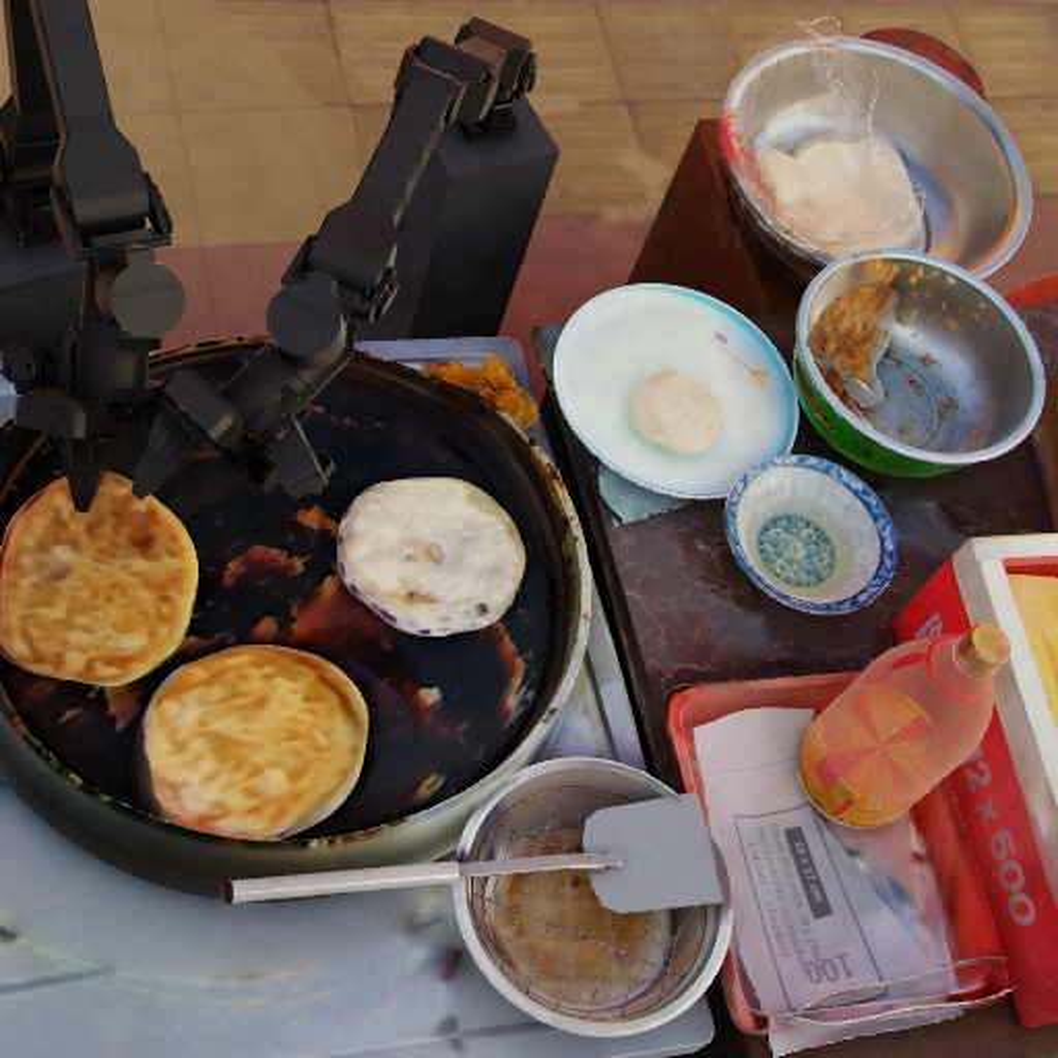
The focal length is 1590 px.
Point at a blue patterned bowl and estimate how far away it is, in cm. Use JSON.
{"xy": [804, 530], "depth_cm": 159.8}
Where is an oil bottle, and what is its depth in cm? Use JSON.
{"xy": [881, 724], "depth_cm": 130.5}
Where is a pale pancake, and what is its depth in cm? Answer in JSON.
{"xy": [461, 546], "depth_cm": 148.4}
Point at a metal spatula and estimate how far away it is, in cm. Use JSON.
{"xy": [666, 873], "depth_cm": 133.0}
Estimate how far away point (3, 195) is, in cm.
157.7
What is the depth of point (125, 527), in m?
1.31
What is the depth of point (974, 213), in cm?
190.9
